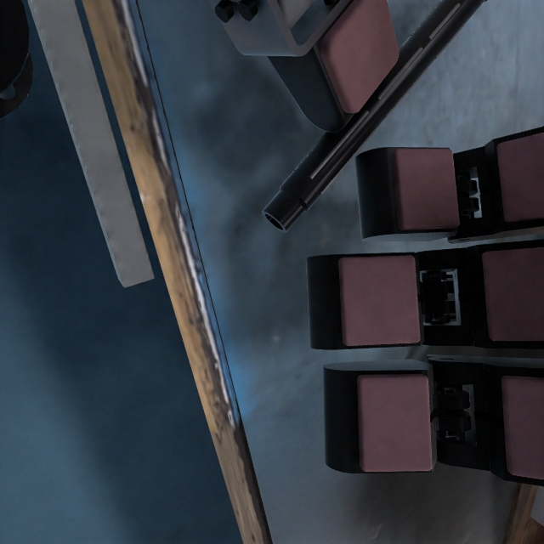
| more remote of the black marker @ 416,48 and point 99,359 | point 99,359 |
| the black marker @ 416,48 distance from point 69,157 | 0.772 m |
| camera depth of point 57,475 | 0.860 m |
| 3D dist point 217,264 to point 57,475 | 0.989 m |
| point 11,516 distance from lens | 0.829 m |
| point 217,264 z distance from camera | 0.127 m |
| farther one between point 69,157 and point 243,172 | point 69,157 |
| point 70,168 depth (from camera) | 0.734 m |
